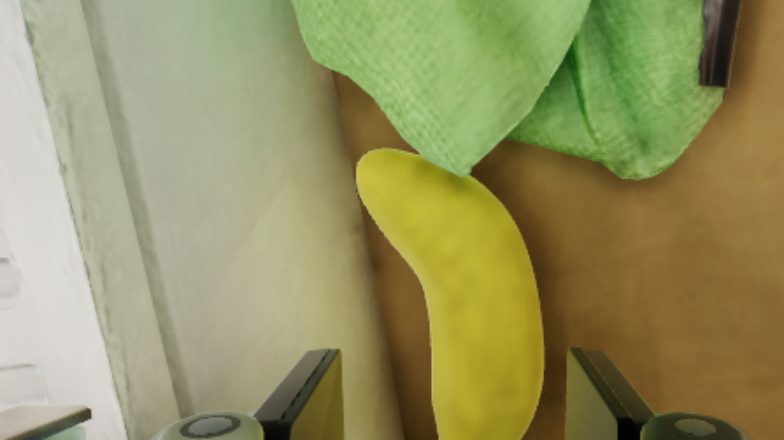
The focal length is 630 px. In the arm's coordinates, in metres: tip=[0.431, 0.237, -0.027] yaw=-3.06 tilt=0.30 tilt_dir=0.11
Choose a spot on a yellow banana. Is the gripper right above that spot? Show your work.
Yellow banana: at (476, 304)
Going straight down, the gripper lands at: (493, 361)
Offset right in the picture ~ -0.005 m
Offset up in the picture ~ 0.014 m
Picture right, in the arm's axes = (cos(yaw), sin(yaw)) = (cos(-3.06), sin(-3.06)) = (-0.997, -0.082)
Picture up, in the arm's axes = (-sin(yaw), cos(yaw)) = (0.082, -0.997)
Move = offset right * picture right + offset up * picture up = -0.005 * (-0.997, -0.082) + 0.014 * (0.082, -0.997) = (0.006, -0.014) m
Target = tip + move = (0.431, 0.237) + (0.006, -0.014) = (0.437, 0.223) m
Length of the move = sqrt(0.006**2 + (-0.014)**2) = 0.015 m
Lined up (within 0.02 m)? 0.015 < 0.02, so yes
